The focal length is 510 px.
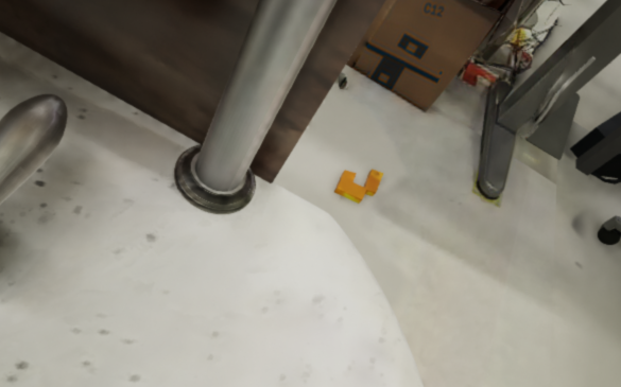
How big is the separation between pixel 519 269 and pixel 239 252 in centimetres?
112.1

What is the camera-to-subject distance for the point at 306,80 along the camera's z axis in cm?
24.3

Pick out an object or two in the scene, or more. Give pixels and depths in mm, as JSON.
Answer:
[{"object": "red packet", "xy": [484, 84], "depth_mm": 1605}, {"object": "orange bracket", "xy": [347, 191], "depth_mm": 1116}]

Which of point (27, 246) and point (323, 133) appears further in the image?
point (323, 133)

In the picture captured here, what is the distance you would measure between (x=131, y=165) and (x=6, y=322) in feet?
0.322

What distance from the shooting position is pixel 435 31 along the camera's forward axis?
4.174 ft

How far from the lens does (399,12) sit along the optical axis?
1.265m

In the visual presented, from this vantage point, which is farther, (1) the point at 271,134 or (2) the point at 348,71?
(2) the point at 348,71

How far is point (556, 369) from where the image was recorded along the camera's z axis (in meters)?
1.101

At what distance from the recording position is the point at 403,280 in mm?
1062

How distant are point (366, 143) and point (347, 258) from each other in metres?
0.989

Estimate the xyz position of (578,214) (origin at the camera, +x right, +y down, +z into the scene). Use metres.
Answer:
(0.765, 0.061, 1.476)

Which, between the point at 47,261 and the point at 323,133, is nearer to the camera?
the point at 47,261

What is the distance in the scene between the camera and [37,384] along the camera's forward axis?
19.3 centimetres

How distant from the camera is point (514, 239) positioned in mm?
1292

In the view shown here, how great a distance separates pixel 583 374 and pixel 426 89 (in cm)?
78.7

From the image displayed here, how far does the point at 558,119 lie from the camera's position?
175.2cm

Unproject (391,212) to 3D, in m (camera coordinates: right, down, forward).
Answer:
(0.183, 0.044, 1.160)
